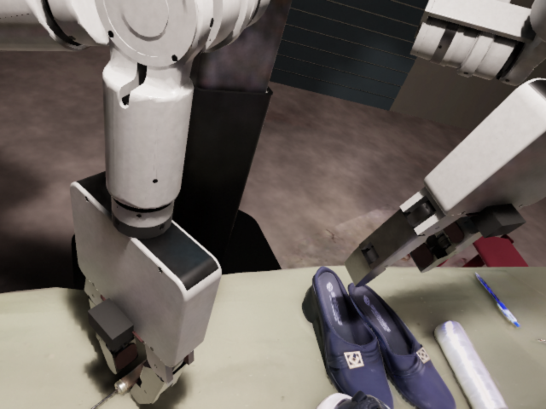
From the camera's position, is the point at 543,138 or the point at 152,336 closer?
the point at 543,138

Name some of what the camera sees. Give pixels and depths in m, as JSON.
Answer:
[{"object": "shiny white cylinder", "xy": [452, 351], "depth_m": 0.659}, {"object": "navy blue slipper", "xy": [352, 339], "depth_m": 0.602}]

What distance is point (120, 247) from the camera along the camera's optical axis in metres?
0.30

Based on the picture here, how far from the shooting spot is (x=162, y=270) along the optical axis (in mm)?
273

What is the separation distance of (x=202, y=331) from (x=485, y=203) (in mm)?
291

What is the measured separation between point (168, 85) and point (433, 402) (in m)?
0.57

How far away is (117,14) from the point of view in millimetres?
201

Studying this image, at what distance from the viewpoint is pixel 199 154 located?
0.65m

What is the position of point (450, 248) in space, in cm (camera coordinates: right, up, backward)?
(22.8, -5.6, -49.2)

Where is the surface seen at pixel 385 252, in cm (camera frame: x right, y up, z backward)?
(12.3, -5.3, -42.0)

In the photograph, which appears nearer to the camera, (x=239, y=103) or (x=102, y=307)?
(x=102, y=307)

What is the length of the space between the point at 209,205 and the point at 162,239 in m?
0.46

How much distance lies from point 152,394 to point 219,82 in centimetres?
43.8

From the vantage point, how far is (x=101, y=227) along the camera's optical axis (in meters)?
0.31

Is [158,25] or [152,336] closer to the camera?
[158,25]

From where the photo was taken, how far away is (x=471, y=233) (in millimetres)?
455

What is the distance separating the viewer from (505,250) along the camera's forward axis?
1.39 m

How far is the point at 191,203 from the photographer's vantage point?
2.368 feet
